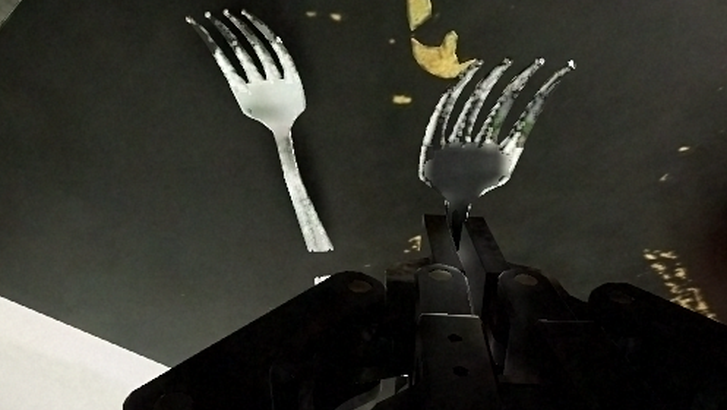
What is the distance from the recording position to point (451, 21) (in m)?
0.183

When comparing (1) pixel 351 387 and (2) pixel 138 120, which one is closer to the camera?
(1) pixel 351 387

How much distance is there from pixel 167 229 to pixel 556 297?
201mm

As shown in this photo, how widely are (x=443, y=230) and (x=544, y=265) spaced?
153 mm

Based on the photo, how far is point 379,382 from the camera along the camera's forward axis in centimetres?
12.6

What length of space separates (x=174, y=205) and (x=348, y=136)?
0.092m

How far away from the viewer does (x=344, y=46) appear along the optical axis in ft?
0.623

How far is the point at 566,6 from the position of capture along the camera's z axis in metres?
0.179

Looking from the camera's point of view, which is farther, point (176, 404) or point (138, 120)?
point (138, 120)

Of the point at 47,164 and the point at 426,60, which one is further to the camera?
the point at 47,164

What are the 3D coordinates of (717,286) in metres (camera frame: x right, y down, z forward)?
(0.187, 0.043, 0.304)

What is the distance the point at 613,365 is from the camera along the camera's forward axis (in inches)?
3.63

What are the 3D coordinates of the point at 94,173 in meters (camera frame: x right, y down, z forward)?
(-0.117, -0.014, 0.238)

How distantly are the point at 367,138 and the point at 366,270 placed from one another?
0.094 metres

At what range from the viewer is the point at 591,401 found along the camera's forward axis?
0.276 ft

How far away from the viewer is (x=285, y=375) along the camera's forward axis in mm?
101

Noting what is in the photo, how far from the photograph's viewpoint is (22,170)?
0.776 ft
